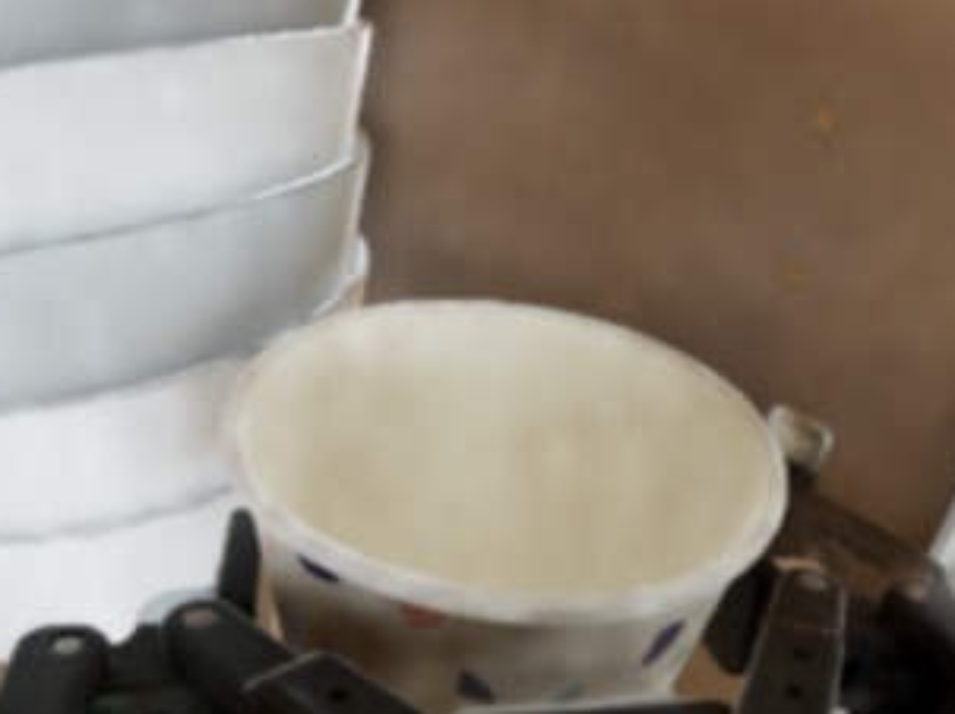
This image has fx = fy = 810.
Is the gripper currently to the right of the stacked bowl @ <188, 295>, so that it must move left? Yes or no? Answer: Yes
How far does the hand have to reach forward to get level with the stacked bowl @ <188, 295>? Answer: Approximately 0.7 centimeters
